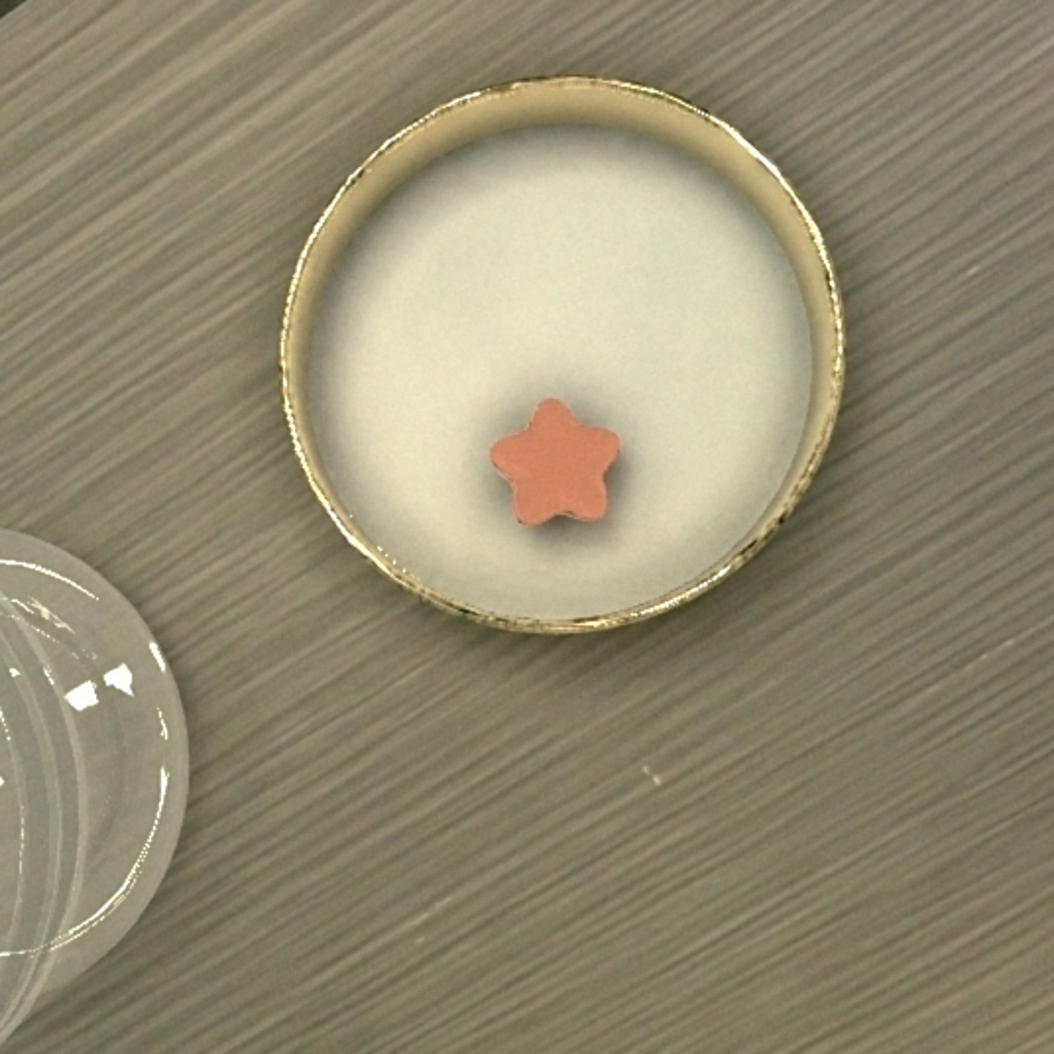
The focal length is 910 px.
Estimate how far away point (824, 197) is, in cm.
14.7
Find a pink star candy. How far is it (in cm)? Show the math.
Position in the image: (557, 441)
Edges: (493, 466), (617, 454)
Apparent span = sqrt((617 - 493)^2 + (466 - 454)^2) = 125 px
True span ≈ 1.9 cm
Distance from the camera = focal length * true span / apparent span = 910 * 1.9 / 125 = 13.8 cm
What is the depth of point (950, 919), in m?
0.142
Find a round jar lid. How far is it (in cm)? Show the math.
Position in the image: (488, 299)
Edges: (279, 354), (845, 354)
Apparent span = 845 - 279 = 566 px
True span ≈ 8.6 cm
Distance from the camera = focal length * true span / apparent span = 910 * 8.6 / 566 = 13.8 cm
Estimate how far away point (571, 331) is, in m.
0.149
